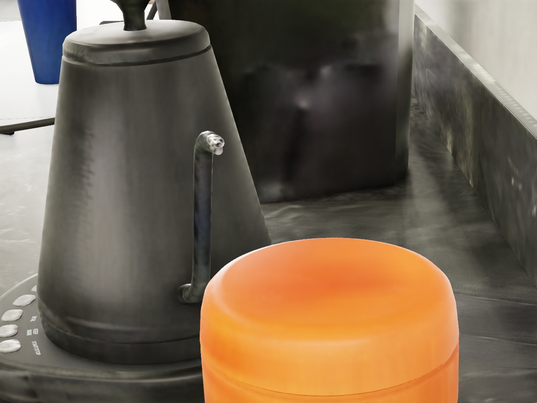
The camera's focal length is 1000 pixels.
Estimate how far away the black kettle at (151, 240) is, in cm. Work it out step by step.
Physical size ≈ 15.9 cm
Edges: (138, 62), (161, 363)
Size in pixels = sqrt((161 - 138)^2 + (363 - 62)^2) = 302 px
Distance from the camera = focal length * physical size / size in pixels = 1000 * 15.9 / 302 = 52.6 cm
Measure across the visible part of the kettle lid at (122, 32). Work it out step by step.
Physical size ≈ 7.5 cm
Edges: (73, 32), (207, 32)
Size in pixels = 207 - 73 = 134 px
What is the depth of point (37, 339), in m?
0.571
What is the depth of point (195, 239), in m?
0.460
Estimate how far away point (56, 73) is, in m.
1.342
